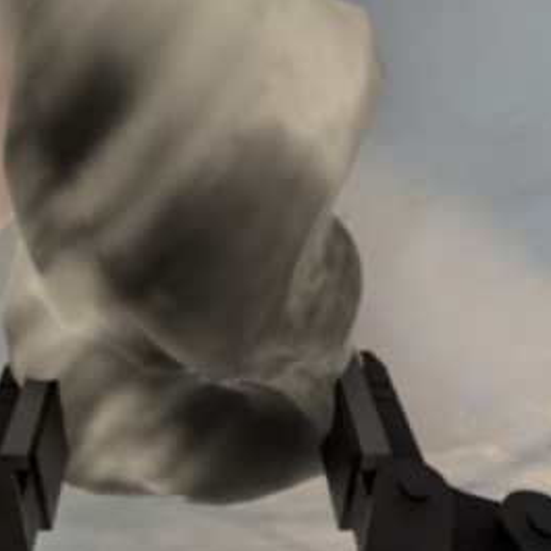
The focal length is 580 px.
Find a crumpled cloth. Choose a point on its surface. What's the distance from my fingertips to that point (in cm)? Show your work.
Where the fingertips would meet: at (195, 365), depth: about 13.7 cm
Crumpled cloth: at (229, 179), depth: about 8.2 cm
Ahead = object depth - fingertip depth = 8.2 - 13.7 = -5.5 cm
Right of the fingertips: about 0.5 cm
Down from the fingertips: about -3.9 cm
Distance = sqrt(ahead^2 + right^2 + down^2) = sqrt((-5.5)^2 + 0.5^2 + (-3.9)^2) = 6.8 cm
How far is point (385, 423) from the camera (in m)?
0.113
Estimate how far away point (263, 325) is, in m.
0.097
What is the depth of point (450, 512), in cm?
9.1
